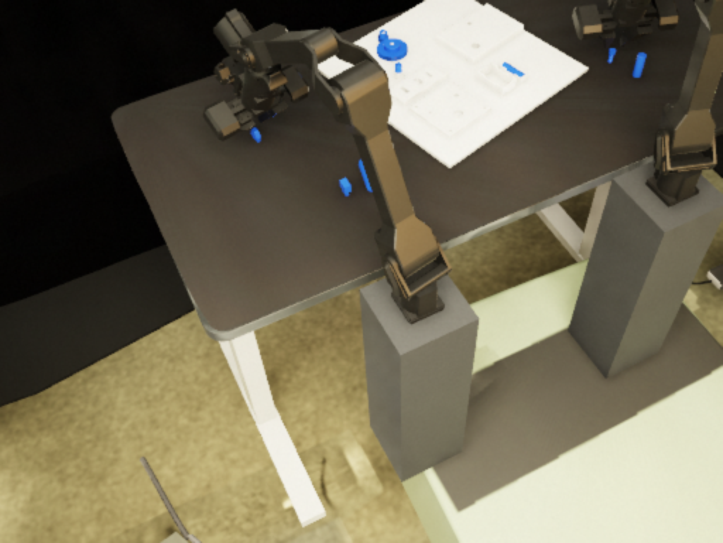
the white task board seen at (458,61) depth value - 1.62 metres.
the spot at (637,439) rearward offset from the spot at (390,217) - 0.51 metres.
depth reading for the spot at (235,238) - 1.38 metres.
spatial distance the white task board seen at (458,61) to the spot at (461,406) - 0.68 metres.
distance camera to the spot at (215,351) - 2.24 metres.
